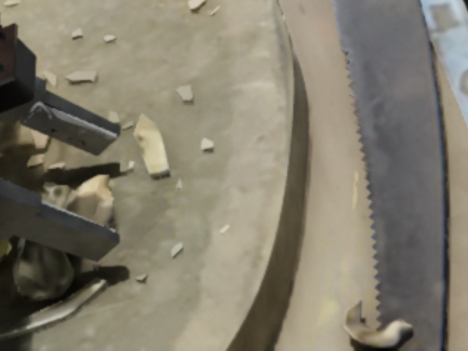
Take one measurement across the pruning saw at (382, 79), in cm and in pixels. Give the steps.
Real span ≈ 3.7 cm
Opposite edges: (349, 86), (435, 70)
Apparent span = √((435 - 349)² + (86 - 70)²) = 87 px
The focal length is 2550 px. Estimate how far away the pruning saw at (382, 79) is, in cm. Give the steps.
Distance = focal length × real span / apparent span = 2550 × 3.7 / 87 = 108.4 cm
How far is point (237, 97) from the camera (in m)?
1.077
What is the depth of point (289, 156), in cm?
105.1
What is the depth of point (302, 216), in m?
1.068
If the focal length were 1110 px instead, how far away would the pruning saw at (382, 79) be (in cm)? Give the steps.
Distance = focal length × real span / apparent span = 1110 × 3.7 / 87 = 47.2 cm
